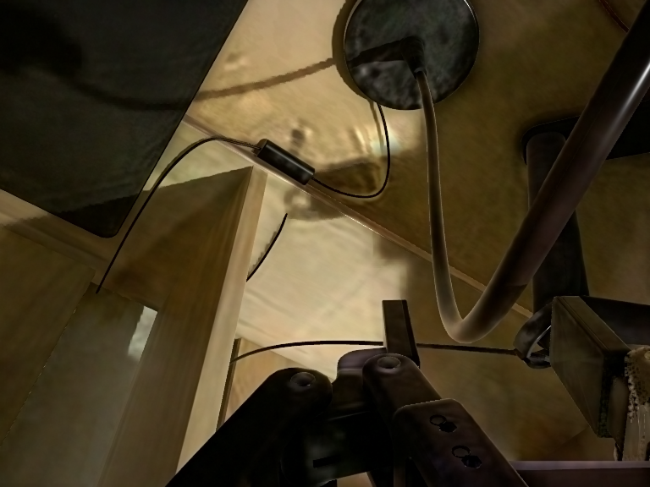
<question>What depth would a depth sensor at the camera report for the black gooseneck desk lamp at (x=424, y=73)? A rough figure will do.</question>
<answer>Approx. 45 cm.</answer>
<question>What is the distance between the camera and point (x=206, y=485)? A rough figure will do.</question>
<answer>Approx. 9 cm.</answer>
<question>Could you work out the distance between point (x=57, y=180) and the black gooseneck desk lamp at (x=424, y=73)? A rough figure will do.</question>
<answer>Approx. 39 cm.</answer>
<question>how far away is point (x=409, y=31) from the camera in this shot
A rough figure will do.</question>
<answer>Approx. 50 cm.</answer>
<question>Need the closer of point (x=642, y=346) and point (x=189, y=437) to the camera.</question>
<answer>Point (x=642, y=346).</answer>
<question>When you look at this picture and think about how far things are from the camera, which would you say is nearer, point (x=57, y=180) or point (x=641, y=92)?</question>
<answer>Point (x=641, y=92).</answer>
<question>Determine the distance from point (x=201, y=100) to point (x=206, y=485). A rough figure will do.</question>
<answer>Approx. 52 cm.</answer>
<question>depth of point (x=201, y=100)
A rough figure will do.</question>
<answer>Approx. 56 cm.</answer>
